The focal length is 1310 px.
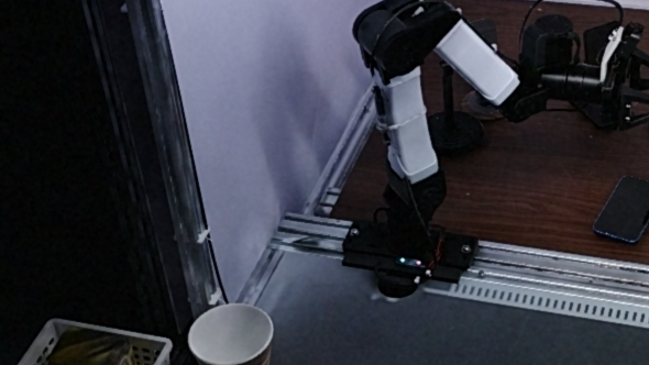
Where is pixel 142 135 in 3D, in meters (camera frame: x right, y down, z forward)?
(-0.238, -0.061, 1.711)

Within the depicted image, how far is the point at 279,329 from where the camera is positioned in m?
1.897

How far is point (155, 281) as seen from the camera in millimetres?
1817

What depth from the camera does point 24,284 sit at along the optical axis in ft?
6.679

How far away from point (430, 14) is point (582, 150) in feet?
1.746

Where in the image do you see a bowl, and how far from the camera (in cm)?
[232, 330], 182.9 cm

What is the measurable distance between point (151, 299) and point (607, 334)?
0.636 m

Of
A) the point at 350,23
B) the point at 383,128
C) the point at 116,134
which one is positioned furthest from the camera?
the point at 350,23

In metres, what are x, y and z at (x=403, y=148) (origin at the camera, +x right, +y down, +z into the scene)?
(0.111, -0.048, 1.850)

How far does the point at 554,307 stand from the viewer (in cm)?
187.4

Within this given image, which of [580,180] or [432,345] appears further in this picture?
[580,180]

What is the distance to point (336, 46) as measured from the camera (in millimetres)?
2240

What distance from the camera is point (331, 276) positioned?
1.972m

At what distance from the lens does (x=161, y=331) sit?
187.1 centimetres

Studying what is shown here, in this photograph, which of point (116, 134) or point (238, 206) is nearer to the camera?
point (116, 134)

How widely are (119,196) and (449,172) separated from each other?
24.87 inches

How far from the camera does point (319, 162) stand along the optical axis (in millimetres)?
2236

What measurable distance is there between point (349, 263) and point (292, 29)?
0.375m
